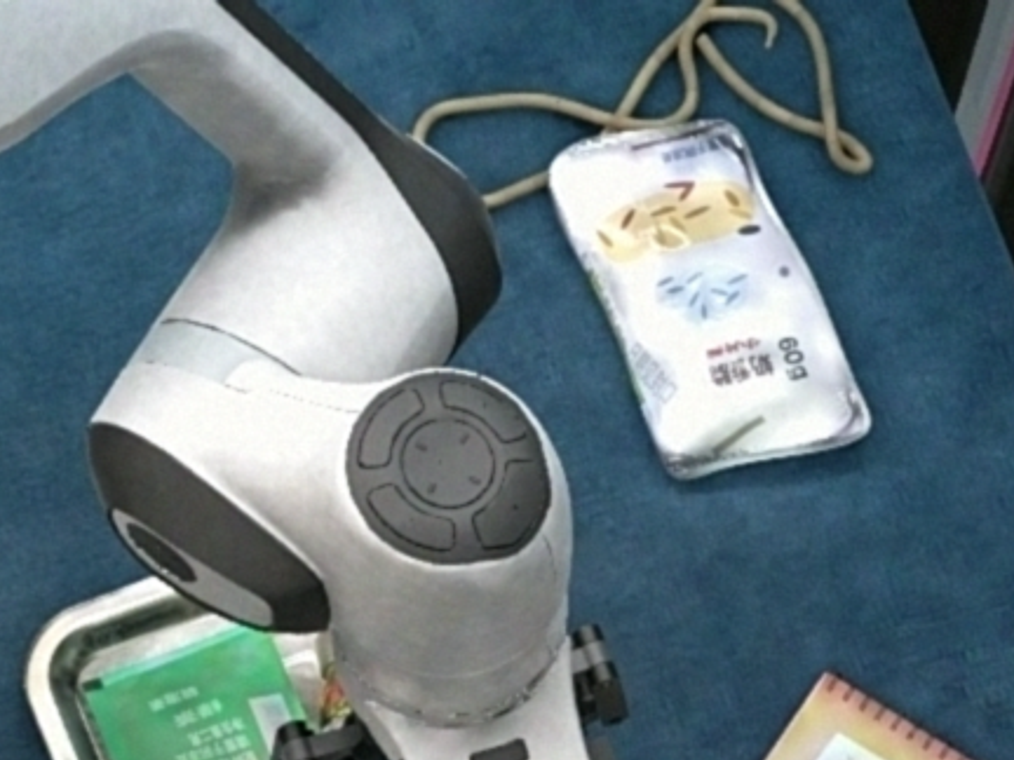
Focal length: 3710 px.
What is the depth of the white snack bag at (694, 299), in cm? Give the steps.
True span ≈ 9.2 cm
Edge pixels: (615, 334), (799, 255)
Span in the image = √((799 - 615)² + (334 - 255)²) = 200 px
Distance from the camera = focal length × true span / span in the image = 3710 × 9.2 / 200 = 170.7 cm
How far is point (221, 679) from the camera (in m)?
1.66
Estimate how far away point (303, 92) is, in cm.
128.5
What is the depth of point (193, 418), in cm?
129.3
